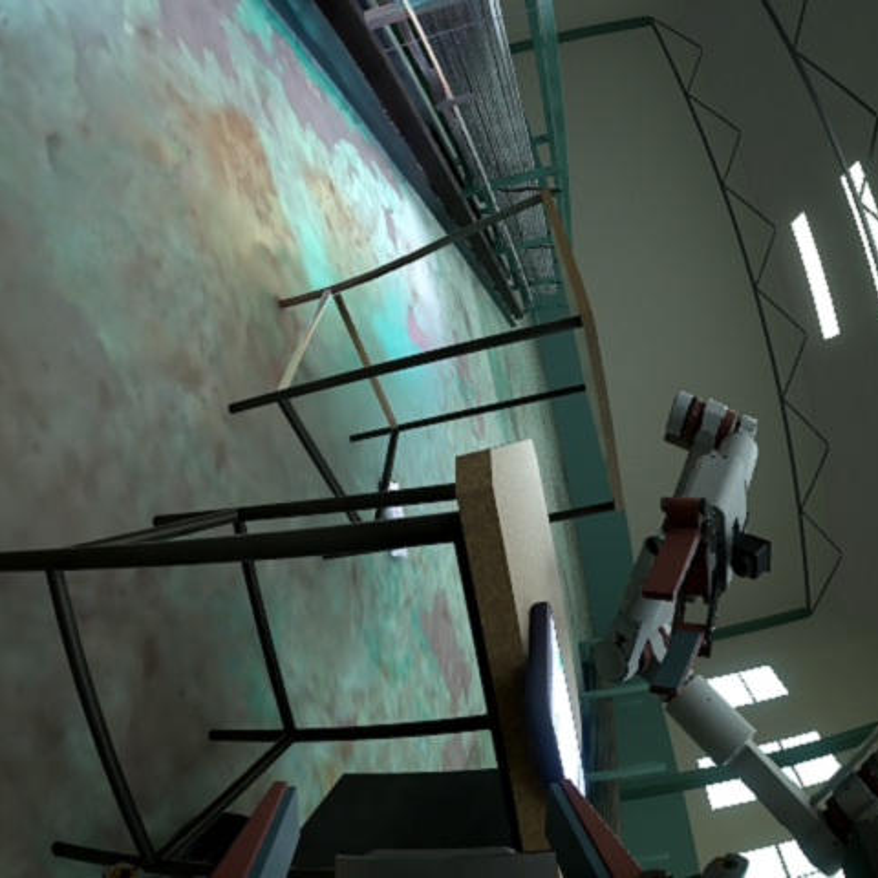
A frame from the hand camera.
(1) Would the surface at (196, 867) remain out ahead of the end effector after it moves 13 centimeters forward? Return JSON.
Solution: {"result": true}
(2) What is the two-direction offset between the gripper axis and the low stool at (511, 525), in cm? Return JSON. Count right and down as positive.
Solution: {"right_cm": 4.7, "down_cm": -8.7}
(3) The smartphone, relative to the gripper: left side or right side? Return JSON.
Solution: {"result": "right"}
(4) How far must the jaws travel forward to reach the level of the smartphone, in cm? Return JSON.
Solution: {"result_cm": 5.2}
(5) Project the fingertip-to-low stool at (511, 525) vector onto the approach axis: how long is it, in cm? Return JSON.
Solution: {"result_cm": 10.8}
(6) Which way, up or down in the wrist camera picture, should the jaws move so they point straight at the smartphone? Return JSON.
Solution: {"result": "up"}
(7) How would you describe where the surface at (683, 595) is, relative to the fingers, on all three gripper axes, in cm? Return JSON. Count right and down and forward as positive.
Solution: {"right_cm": 20.8, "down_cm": -2.3, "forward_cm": 24.1}
(8) wrist view, how much up or down to line the jaws with the surface at (196, 867), in cm? Return JSON. Positive means down.
Solution: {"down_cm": 17.8}
